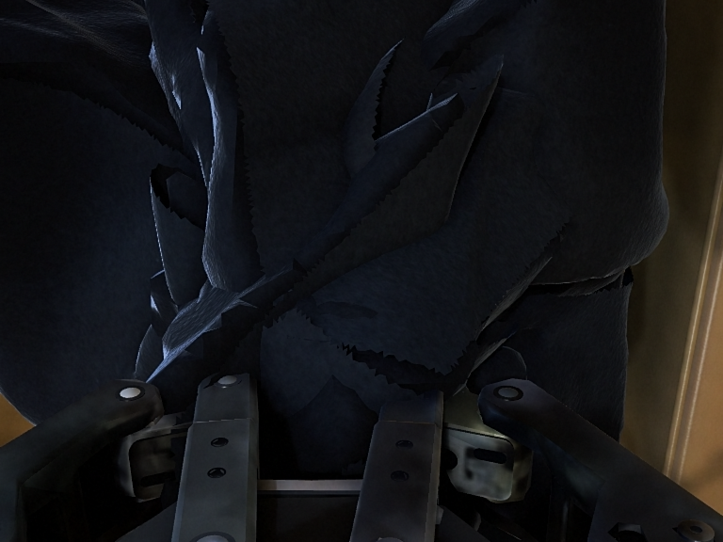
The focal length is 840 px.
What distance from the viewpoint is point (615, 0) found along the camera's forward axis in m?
0.22

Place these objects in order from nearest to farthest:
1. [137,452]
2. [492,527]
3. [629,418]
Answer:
[137,452] → [492,527] → [629,418]

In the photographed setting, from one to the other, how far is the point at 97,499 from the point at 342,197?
3.24 inches

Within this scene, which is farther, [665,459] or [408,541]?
[665,459]

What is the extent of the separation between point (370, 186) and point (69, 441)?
0.271ft

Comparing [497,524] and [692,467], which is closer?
[497,524]

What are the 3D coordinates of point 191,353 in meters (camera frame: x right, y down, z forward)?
(-0.035, 0.017, 0.174)

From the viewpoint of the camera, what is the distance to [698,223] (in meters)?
0.30

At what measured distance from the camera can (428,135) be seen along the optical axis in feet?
0.62

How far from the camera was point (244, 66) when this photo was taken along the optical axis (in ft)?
0.60

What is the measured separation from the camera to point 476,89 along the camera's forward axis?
0.20 meters

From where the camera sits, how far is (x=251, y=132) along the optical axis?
183 millimetres

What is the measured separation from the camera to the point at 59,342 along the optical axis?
0.865 ft

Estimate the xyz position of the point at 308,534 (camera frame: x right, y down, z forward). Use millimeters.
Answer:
(-8, 41, 132)

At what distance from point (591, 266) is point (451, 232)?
0.06m

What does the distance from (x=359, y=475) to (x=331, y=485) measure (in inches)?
0.44

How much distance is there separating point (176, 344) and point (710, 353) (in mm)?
202

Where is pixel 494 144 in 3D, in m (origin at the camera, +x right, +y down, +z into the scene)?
(0.033, -0.031, 0.208)

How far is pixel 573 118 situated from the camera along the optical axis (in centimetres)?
21.9

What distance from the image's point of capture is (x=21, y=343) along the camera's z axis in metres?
0.27

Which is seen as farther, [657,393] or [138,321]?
[657,393]

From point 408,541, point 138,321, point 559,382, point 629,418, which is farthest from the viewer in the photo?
point 629,418

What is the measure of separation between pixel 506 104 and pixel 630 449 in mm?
204
